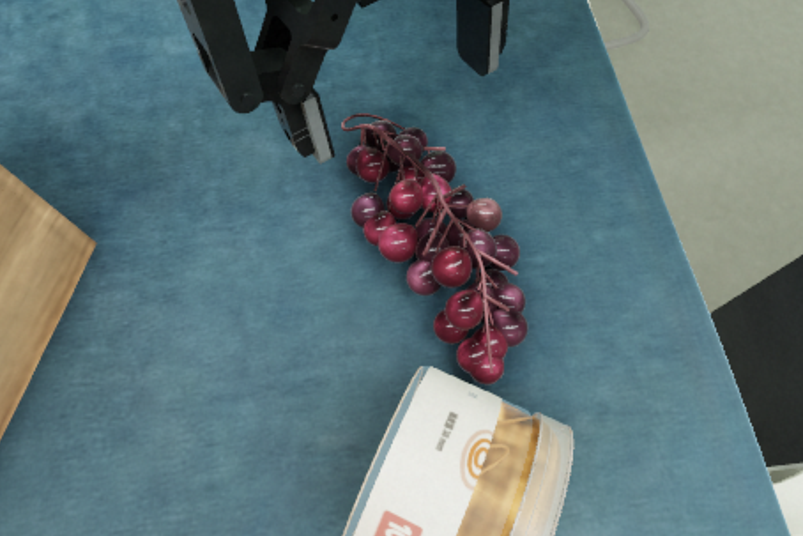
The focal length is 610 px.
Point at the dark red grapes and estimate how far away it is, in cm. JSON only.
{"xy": [434, 191], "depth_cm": 29.9}
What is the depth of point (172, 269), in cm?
32.2
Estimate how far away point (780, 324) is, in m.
0.48
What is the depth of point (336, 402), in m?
0.29
